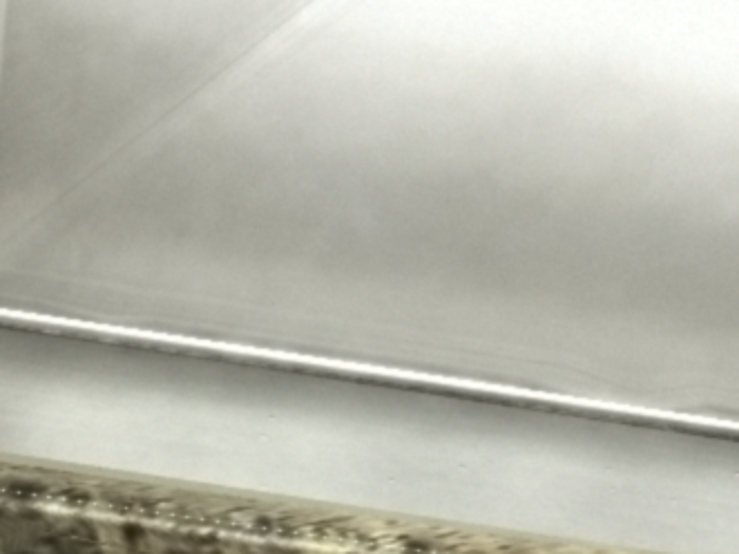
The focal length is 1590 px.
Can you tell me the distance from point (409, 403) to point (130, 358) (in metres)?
0.110

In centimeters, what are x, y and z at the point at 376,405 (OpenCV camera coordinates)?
(0.3, 4.9, 60.9)

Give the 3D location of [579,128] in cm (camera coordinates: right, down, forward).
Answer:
(8.0, -5.7, 61.9)

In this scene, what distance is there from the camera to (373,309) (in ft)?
2.078

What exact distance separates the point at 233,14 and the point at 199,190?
6.9cm

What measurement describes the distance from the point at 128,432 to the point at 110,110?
0.141 metres

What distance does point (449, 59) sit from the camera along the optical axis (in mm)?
613

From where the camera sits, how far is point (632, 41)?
0.612 meters

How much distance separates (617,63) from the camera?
2.013 feet

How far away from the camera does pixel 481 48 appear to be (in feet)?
2.009

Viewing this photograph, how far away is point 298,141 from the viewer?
2.032 feet

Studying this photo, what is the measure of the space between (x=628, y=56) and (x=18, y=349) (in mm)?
257

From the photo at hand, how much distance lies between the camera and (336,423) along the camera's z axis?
22.89 inches

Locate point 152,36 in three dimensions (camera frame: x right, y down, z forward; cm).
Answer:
(-8.2, -9.1, 60.9)

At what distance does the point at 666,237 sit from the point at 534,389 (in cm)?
7.9

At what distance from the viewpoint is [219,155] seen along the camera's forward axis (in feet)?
2.036

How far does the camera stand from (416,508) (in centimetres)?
51.4
